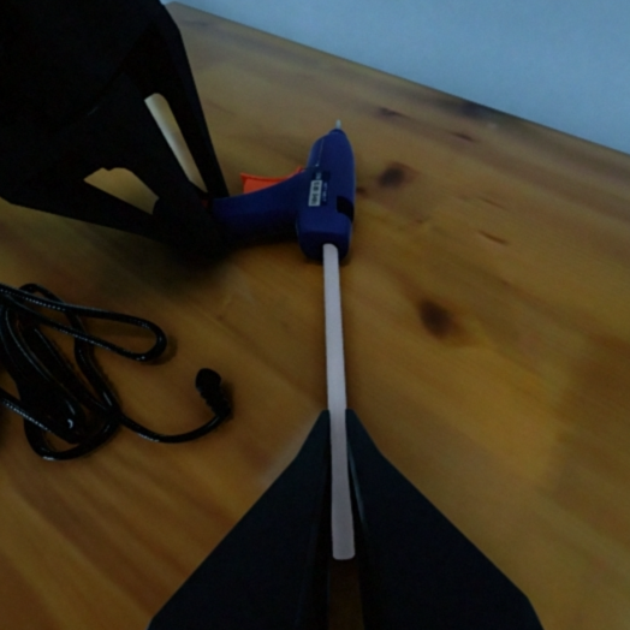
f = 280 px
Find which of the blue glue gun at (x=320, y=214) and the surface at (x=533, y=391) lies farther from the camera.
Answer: blue glue gun at (x=320, y=214)
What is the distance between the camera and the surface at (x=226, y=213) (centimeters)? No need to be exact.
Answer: 16
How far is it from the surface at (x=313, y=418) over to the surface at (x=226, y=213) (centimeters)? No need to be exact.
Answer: 12
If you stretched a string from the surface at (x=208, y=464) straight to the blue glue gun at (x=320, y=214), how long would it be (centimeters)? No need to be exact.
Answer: 13
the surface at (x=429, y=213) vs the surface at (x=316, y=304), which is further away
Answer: surface at (x=429, y=213)
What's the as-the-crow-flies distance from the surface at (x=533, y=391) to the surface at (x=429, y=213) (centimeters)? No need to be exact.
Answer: 12
